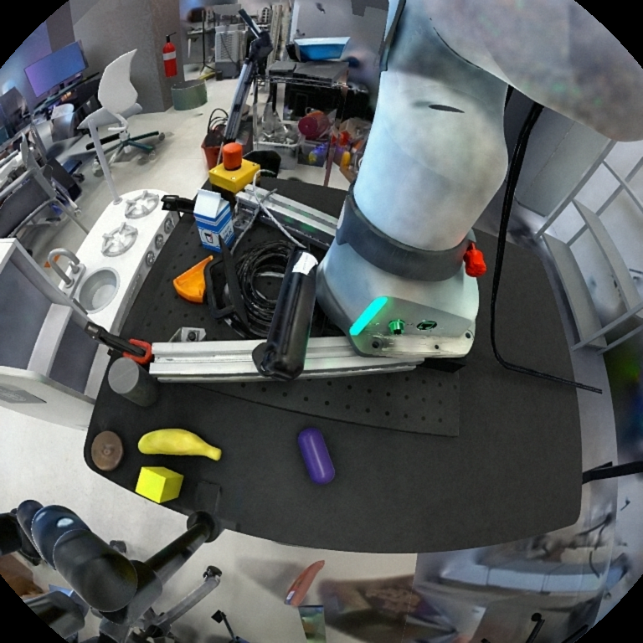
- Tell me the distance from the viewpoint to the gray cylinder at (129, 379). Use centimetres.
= 25.6
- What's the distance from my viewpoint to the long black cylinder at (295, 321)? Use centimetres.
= 28.3
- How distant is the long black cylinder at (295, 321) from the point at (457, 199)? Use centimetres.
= 18.8
